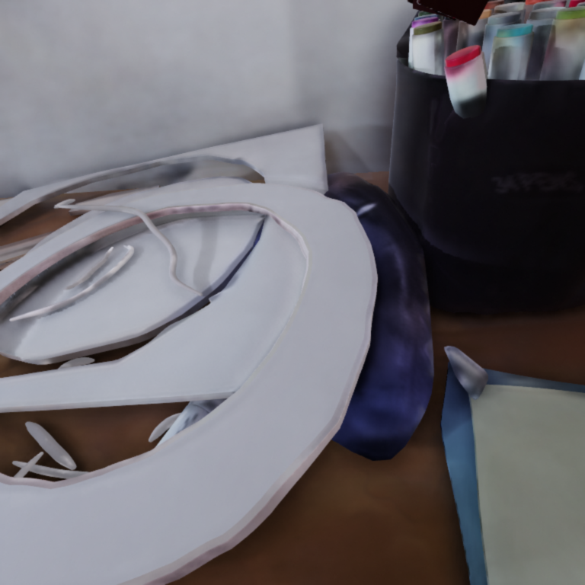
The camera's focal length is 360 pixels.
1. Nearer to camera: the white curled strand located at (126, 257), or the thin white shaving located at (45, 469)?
The thin white shaving
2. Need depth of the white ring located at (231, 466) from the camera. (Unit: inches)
Around 4.6 inches
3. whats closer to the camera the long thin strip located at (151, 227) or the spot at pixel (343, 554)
The spot at pixel (343, 554)
